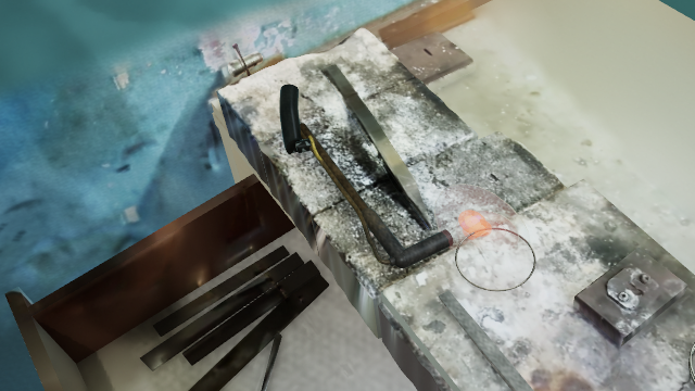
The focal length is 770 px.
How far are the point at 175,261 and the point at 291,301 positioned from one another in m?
0.132

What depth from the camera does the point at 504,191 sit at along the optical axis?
66.4 centimetres

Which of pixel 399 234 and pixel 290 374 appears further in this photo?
pixel 290 374

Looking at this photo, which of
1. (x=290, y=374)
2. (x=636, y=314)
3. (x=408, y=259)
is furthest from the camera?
(x=290, y=374)

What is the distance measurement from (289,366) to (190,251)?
164mm

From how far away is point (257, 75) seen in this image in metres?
0.795

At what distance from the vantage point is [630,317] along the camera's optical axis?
54.8 cm

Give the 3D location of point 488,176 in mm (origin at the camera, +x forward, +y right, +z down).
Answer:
(677, 123, -17)

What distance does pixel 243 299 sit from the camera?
0.851 meters

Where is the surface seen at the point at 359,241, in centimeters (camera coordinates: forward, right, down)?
(64.3, 1.0, 3.8)

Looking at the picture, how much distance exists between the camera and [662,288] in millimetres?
562

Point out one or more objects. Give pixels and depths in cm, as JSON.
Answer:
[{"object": "brown block", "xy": [622, 295], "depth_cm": 55.5}, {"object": "dark flat bar", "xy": [241, 357], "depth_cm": 80.5}, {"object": "pointed metal bar", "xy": [391, 164], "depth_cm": 68.3}]

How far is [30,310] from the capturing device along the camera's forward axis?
2.519ft

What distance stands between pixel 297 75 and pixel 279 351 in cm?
28.6

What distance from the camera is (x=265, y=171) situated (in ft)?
2.450

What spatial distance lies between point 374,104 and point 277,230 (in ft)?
0.725

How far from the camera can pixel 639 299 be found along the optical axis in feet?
1.820

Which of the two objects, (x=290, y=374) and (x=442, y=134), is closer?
(x=442, y=134)
